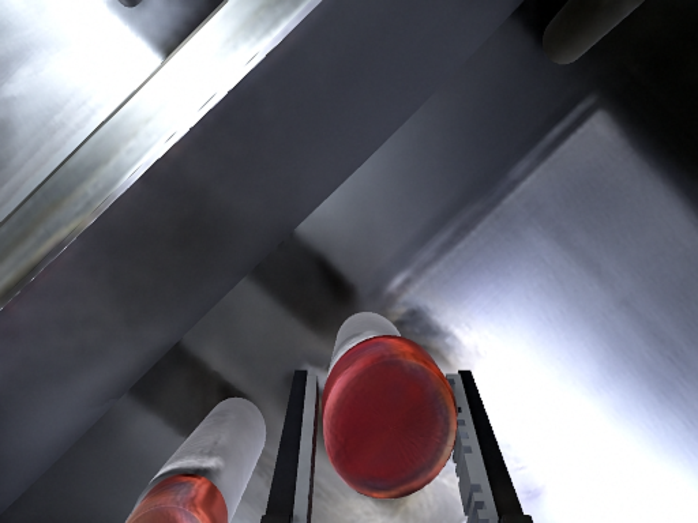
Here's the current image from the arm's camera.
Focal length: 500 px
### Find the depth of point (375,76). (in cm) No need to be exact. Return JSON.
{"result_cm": 16}

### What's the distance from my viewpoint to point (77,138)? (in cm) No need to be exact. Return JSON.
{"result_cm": 21}

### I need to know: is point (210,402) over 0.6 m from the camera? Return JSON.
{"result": false}

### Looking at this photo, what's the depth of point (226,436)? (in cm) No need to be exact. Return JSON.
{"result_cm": 21}

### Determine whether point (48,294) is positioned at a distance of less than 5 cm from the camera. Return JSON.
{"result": false}

